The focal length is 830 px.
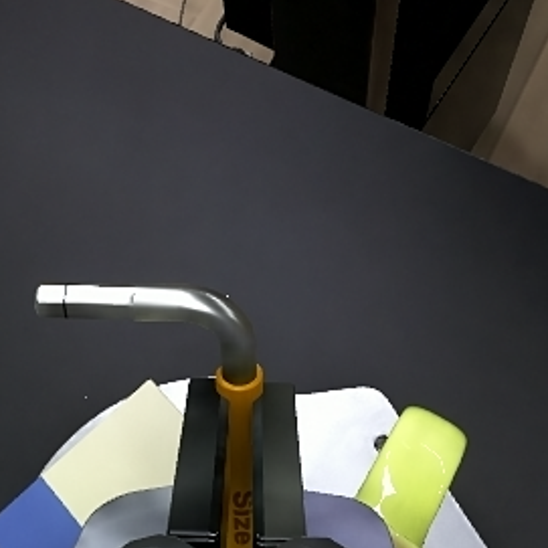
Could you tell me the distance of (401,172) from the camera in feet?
1.273

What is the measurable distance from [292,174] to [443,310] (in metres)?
0.095

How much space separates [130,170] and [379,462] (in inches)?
9.58

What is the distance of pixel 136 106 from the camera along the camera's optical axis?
0.410 m

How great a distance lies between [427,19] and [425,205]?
1.553ft

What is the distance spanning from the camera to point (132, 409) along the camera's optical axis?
10.99 inches

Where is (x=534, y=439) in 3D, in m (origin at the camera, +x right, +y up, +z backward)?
(0.104, -0.066, -0.335)

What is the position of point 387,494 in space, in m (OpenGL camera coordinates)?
(0.025, -0.049, -0.185)

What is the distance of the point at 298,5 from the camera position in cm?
55.7

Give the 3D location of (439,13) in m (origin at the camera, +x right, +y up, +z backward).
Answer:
(0.161, 0.254, -0.797)

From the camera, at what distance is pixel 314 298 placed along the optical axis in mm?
364

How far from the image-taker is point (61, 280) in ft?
1.221

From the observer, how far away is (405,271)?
1.204 feet

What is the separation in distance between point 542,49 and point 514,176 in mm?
1070

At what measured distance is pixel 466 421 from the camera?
1.111 feet

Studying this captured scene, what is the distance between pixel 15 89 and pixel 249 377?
33.5 cm

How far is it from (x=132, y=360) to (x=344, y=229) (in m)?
0.112

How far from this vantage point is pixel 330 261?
371 millimetres
